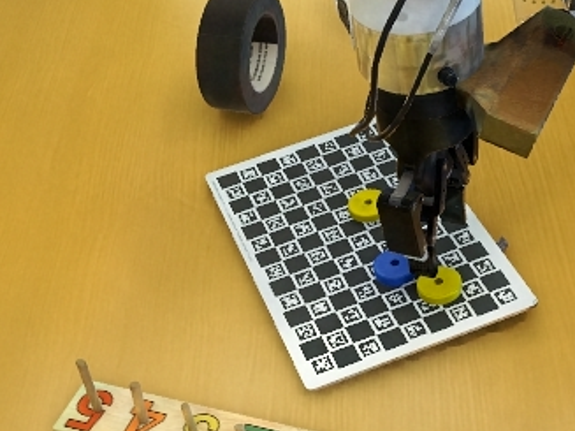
Prompt: Camera distance of the yellow disc at (435, 294) (cm)? Round it.
Response: around 93 centimeters

Prompt: what is distance between the yellow disc at (435, 294) and the black tape roll at (243, 83)
Answer in cm. Round it.
Response: around 33 centimeters

Prompt: how far apart pixel (366, 317) and pixel (533, 375)
Answer in cm. Round it.
Response: around 14 centimeters

